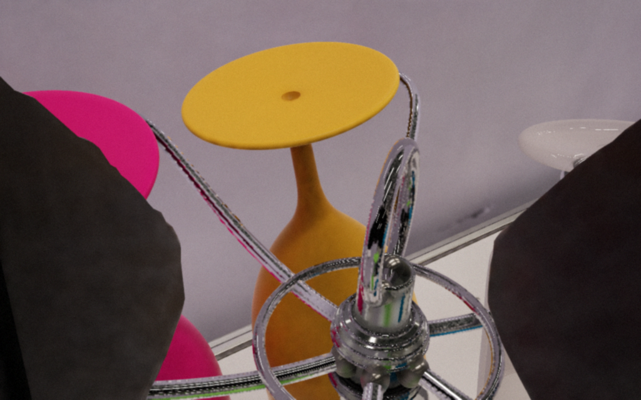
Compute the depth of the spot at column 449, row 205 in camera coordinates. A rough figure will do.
72cm
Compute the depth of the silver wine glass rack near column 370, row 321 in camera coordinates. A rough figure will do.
12cm
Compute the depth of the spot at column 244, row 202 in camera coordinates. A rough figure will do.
52cm
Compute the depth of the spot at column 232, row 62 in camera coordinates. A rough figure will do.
22cm
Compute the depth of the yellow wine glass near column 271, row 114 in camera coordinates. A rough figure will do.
19cm
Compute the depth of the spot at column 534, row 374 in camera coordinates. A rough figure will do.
8cm
